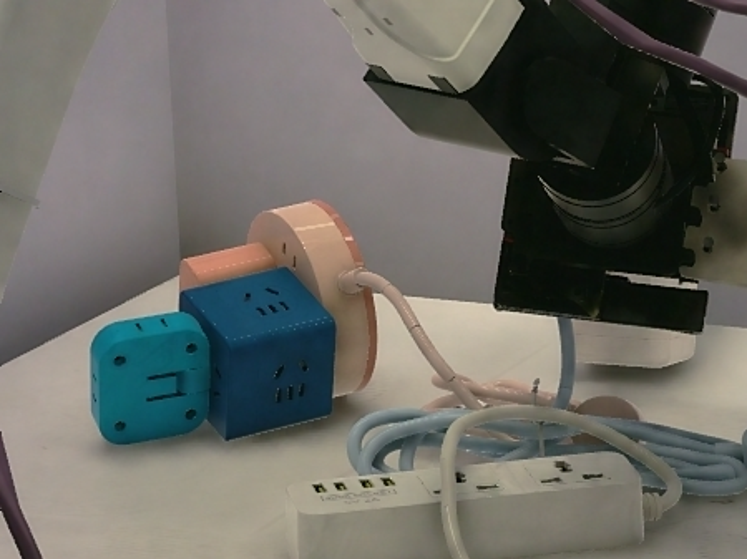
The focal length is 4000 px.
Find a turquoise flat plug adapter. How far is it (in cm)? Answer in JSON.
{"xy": [145, 387], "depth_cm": 198.0}
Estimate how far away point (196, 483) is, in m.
1.94
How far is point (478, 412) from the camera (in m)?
1.86
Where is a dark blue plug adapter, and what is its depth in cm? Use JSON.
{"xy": [283, 372], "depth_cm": 199.1}
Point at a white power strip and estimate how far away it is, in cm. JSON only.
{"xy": [540, 505], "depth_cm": 181.5}
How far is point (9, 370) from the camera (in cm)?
213.1
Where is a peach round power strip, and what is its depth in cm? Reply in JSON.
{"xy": [304, 238], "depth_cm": 201.5}
